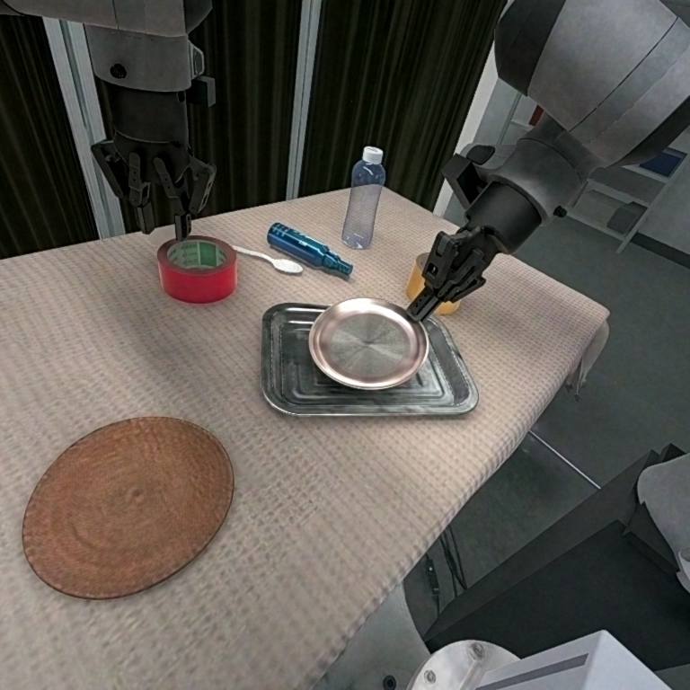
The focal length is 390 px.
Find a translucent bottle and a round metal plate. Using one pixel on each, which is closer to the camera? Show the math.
Translucent bottle: pixel (364, 213), depth ~ 66.6 cm
Round metal plate: pixel (359, 326), depth ~ 48.4 cm
Depths: 48.4 < 66.6
Closer: round metal plate
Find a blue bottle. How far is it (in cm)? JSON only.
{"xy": [283, 233], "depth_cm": 63.5}
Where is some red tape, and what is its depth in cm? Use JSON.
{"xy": [211, 281], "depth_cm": 50.8}
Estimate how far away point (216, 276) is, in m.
0.507
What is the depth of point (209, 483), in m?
0.345
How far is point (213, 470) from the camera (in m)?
0.355
